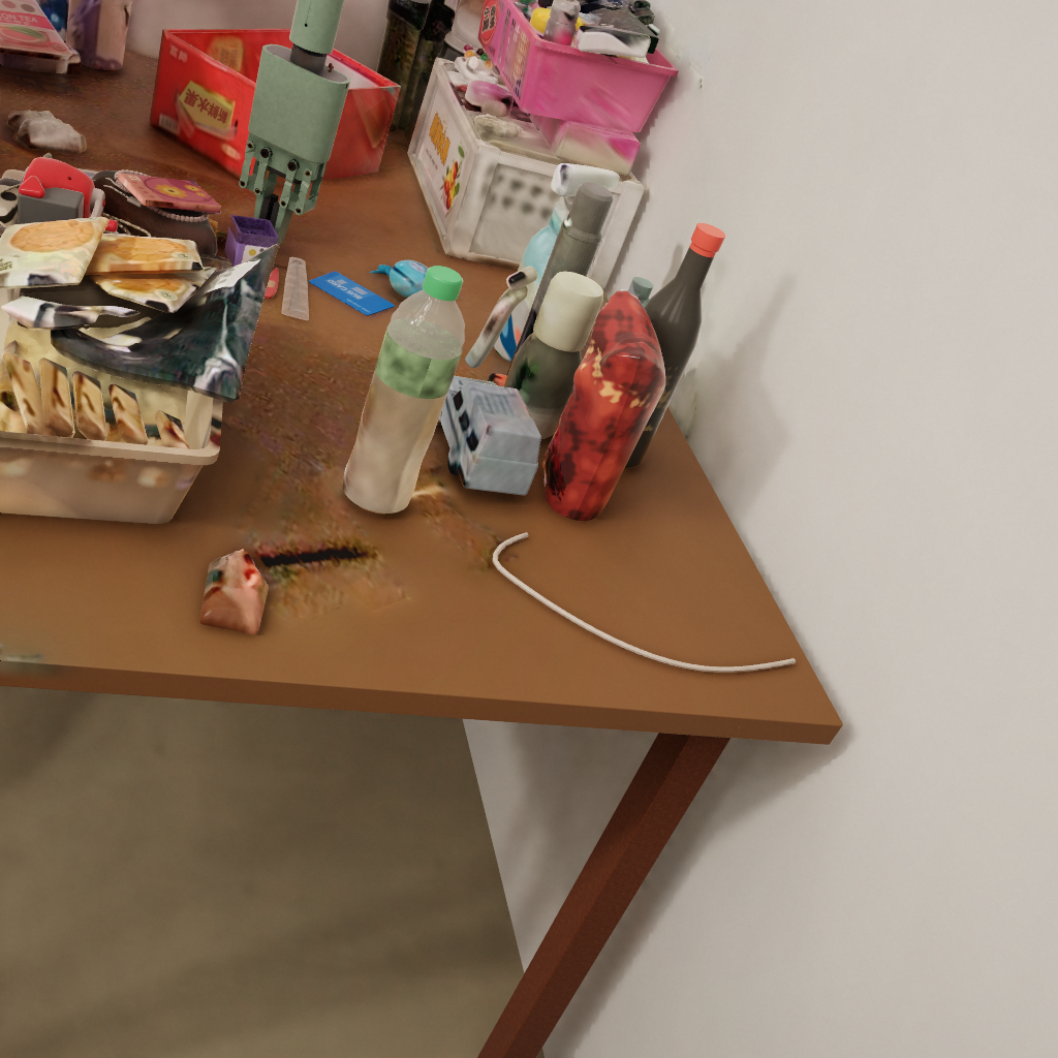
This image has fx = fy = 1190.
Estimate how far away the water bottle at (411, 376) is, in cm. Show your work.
Actual span ≈ 22.6 cm
Edge pixels: (367, 510), (448, 267)
Apparent span = √((448 - 367)² + (510 - 267)²) = 256 px
Distance = focal length · actual span / apparent span = 1190 · 22.6 / 256 = 105.1 cm
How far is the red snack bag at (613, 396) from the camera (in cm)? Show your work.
Actual span ≈ 20.7 cm
Edge pixels: (568, 517), (645, 312)
Apparent span = √((645 - 568)² + (517 - 312)²) = 219 px
Distance = focal length · actual span / apparent span = 1190 · 20.7 / 219 = 112.5 cm
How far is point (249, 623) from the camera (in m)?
0.877
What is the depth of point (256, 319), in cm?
100.2
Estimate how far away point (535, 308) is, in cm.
127.6
